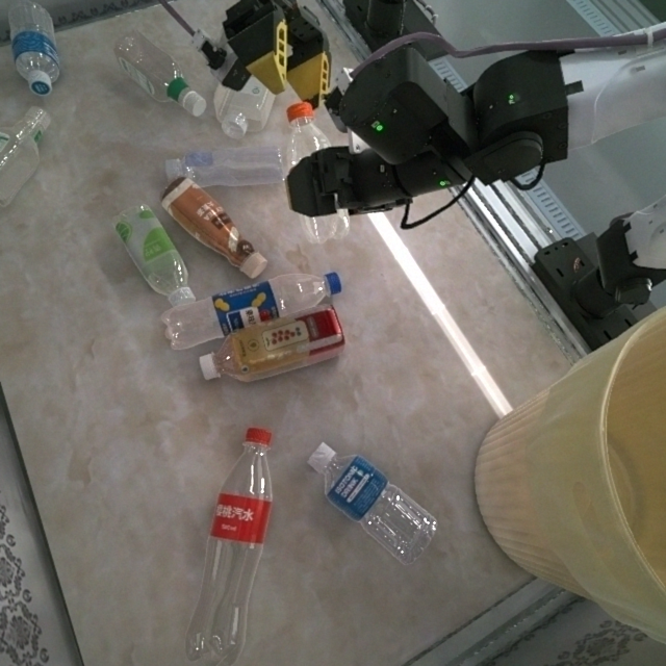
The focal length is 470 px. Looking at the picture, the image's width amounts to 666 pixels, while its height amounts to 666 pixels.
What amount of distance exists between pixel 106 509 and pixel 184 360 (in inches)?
7.85

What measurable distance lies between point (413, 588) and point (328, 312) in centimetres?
34.4

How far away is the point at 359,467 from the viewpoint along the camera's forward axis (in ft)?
1.761

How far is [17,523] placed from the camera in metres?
0.524

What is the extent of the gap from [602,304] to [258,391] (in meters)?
0.477

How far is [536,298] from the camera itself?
2.369 ft

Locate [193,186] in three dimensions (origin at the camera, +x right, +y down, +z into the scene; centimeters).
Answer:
(-19.6, -20.5, 65.4)

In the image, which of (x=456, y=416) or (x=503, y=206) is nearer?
(x=456, y=416)

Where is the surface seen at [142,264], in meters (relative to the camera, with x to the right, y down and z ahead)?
(-0.250, -0.089, 0.611)

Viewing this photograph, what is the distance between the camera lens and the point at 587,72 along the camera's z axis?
0.333 m

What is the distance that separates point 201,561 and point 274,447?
0.497ft

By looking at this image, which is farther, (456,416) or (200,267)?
(200,267)

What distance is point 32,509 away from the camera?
0.567 m

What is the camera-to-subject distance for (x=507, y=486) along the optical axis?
48.2cm

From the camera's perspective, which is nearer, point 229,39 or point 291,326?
point 229,39

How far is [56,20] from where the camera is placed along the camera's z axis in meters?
0.876

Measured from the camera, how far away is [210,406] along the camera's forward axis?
0.607 m
